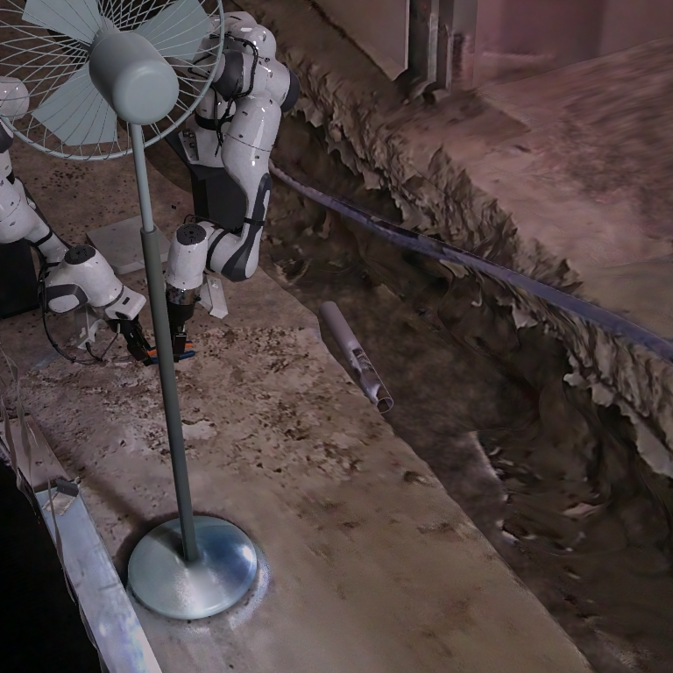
**Question:** Given the spot at <552, 36> and the long purple strip located at <537, 288>, return the one farther from the camera.
**Answer:** the spot at <552, 36>

**Question:** please estimate depth for the spot at <518, 258>
**Answer:** approximately 3.67 metres

**Question:** In this image, which is closer: the spot at <446, 233> or the spot at <3, 216>?
**Answer:** the spot at <3, 216>

